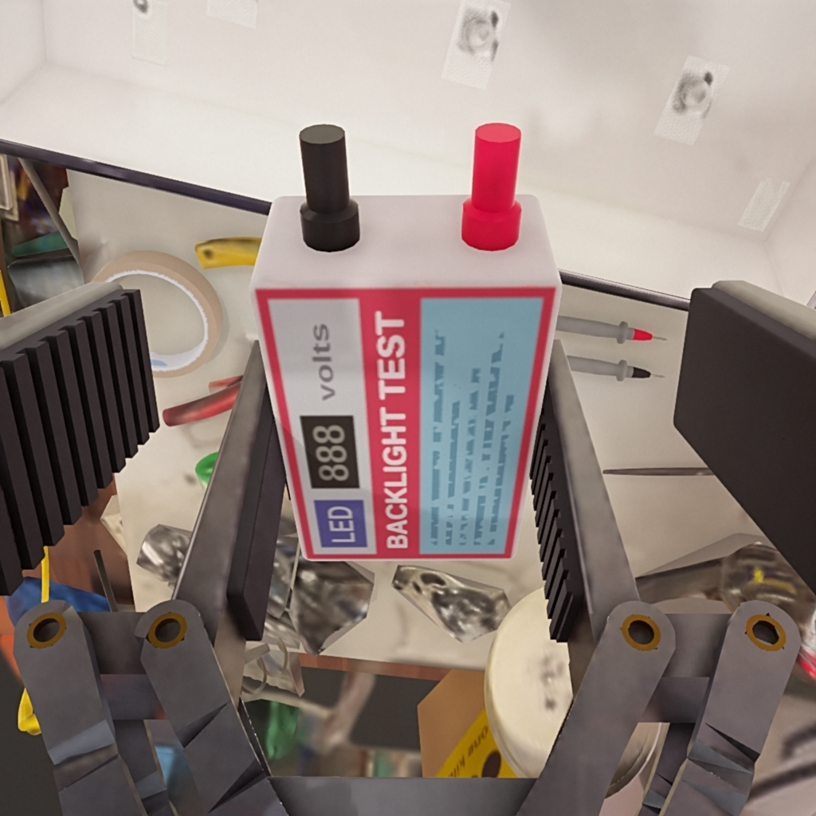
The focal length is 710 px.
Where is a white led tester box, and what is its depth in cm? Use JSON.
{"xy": [431, 321], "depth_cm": 13.1}
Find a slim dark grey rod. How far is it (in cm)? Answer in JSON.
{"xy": [700, 469], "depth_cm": 56.4}
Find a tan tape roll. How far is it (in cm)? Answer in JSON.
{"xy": [116, 268], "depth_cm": 45.2}
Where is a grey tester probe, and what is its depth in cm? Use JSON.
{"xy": [578, 324], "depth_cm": 48.2}
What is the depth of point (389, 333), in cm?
13.3
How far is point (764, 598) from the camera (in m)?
0.558
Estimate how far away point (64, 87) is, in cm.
39.1
